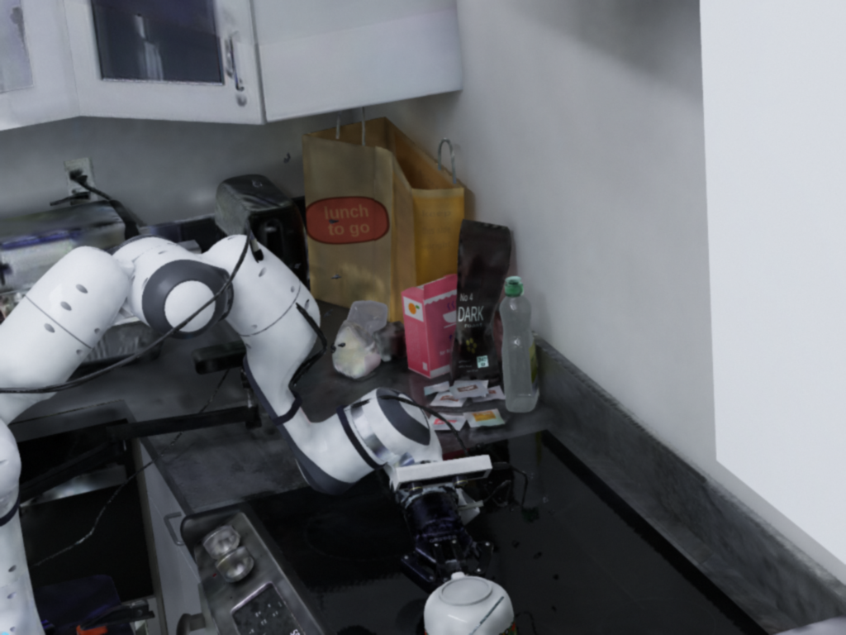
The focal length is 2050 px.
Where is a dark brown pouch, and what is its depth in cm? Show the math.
Position in the image: (477, 360)
Edges: (474, 380), (485, 223)
Size in pixels = sqrt((485 - 474)^2 + (380 - 223)^2) = 157 px
Real size: about 27.1 cm
Distance from the camera = focal length * real size / size in pixels = 2050 * 27.1 / 157 = 353.9 cm
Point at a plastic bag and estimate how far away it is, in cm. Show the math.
Position in the image: (362, 357)
Edges: (336, 335), (375, 341)
Size in pixels = sqrt((375 - 336)^2 + (341 - 335)^2) = 39 px
Real size: about 7.0 cm
Distance from the camera = focal length * real size / size in pixels = 2050 * 7.0 / 39 = 367.9 cm
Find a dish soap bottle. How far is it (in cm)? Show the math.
Position in the image: (524, 370)
Edges: (514, 297), (522, 412)
Size in pixels = sqrt((522 - 514)^2 + (412 - 297)^2) = 115 px
Real size: about 19.7 cm
Distance from the camera = focal length * real size / size in pixels = 2050 * 19.7 / 115 = 351.2 cm
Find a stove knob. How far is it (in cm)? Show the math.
Position in the image: (235, 563)
Edges: (221, 575), (250, 553)
Size in pixels = sqrt((250 - 221)^2 + (575 - 553)^2) = 36 px
Real size: about 5.3 cm
Distance from the camera = focal length * real size / size in pixels = 2050 * 5.3 / 36 = 301.8 cm
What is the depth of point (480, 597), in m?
2.668
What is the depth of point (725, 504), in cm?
285.1
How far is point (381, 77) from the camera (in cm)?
353.4
